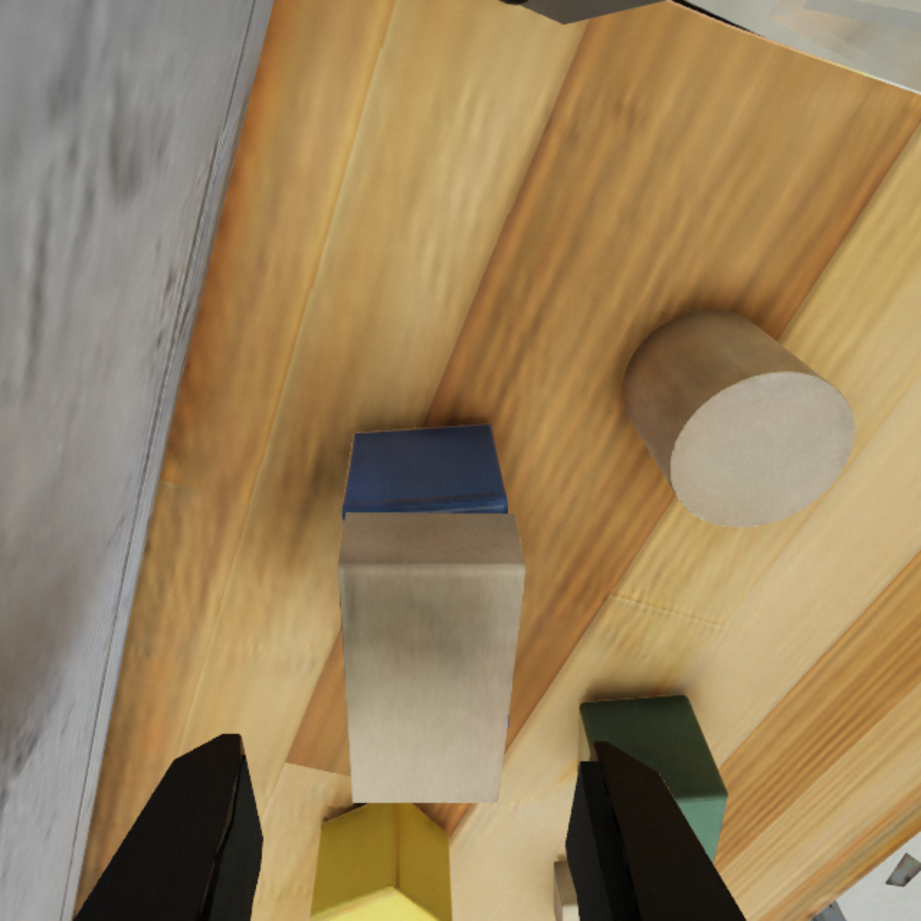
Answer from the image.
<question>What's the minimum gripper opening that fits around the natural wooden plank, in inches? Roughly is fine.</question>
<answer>1 inch</answer>
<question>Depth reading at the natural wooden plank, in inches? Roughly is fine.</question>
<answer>4 inches</answer>
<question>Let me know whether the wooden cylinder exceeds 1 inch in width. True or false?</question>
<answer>true</answer>
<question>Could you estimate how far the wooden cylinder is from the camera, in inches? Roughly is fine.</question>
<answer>4 inches</answer>
